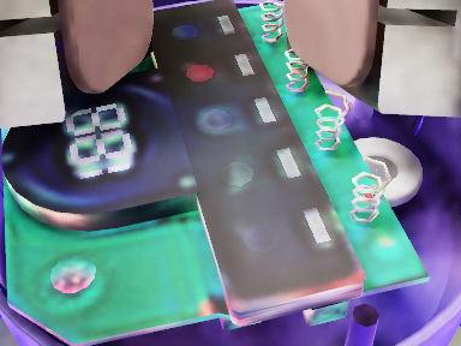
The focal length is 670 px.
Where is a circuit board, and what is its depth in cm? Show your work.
Location: (219, 180)
Endpoints: (3, 186), (361, 153)
Size in pixels = √((361 − 3)² + (186 − 153)²) = 360 px
True size ≈ 6.6 cm
Depth = focal length × true size / size in pixels = 670 × 6.6 / 360 = 12.3 cm
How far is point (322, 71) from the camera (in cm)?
12.3
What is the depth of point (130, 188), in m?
0.117
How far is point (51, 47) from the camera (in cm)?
10.6
